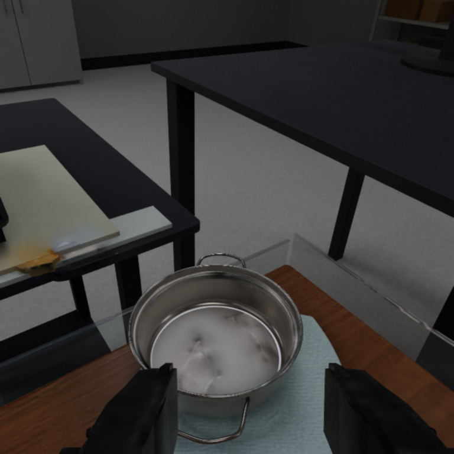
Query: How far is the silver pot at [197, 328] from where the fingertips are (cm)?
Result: 13.0
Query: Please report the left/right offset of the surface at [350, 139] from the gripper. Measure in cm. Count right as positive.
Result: 13.2
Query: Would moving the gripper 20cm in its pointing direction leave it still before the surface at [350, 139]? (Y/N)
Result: Y
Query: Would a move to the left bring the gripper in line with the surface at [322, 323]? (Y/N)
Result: N
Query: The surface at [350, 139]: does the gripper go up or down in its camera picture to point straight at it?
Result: up
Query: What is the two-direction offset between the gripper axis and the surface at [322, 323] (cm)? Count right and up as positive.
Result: (6.1, -2.3)
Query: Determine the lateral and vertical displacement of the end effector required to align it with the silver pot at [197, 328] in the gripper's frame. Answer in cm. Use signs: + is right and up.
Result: (-2.8, -1.9)
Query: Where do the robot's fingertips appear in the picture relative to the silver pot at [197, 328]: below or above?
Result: below
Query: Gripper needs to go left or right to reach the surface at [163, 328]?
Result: left
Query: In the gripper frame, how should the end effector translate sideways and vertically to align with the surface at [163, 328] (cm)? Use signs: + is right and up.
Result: (-5.0, -1.9)
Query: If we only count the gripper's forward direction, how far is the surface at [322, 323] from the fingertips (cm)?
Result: 14.7
